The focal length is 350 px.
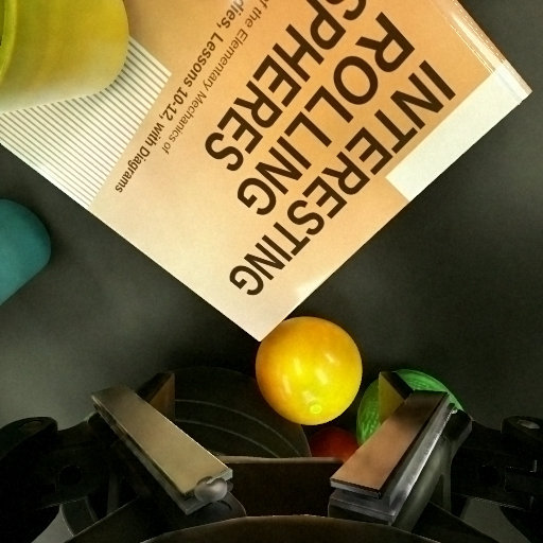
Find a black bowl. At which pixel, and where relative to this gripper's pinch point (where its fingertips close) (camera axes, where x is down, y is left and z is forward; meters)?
[244,388], offset (0.028, 0.021, 0.078)

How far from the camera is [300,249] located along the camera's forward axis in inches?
7.61

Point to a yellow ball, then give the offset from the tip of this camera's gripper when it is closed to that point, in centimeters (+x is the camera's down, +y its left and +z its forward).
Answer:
(310, 370), offset (0.8, -2.1, 5.0)

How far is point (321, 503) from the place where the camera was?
69 millimetres

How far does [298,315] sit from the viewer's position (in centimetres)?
26.1

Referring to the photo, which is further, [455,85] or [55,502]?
[455,85]

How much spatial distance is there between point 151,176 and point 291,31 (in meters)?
0.096

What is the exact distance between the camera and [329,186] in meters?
0.178

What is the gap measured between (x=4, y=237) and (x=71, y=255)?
51 millimetres

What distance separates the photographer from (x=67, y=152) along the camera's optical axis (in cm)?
18.3

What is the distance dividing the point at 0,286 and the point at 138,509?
19.4 cm

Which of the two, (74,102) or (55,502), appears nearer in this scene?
(55,502)

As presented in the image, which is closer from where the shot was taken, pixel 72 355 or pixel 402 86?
pixel 402 86

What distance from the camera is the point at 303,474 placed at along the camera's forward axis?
0.079 metres

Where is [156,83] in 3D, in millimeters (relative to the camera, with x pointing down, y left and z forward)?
(-90, 55, 166)

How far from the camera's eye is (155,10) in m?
0.154

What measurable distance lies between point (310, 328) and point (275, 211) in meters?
0.082

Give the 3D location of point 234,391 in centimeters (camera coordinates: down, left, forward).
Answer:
(8.0, 2.4, 23.1)

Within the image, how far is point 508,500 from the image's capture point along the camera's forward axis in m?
0.094
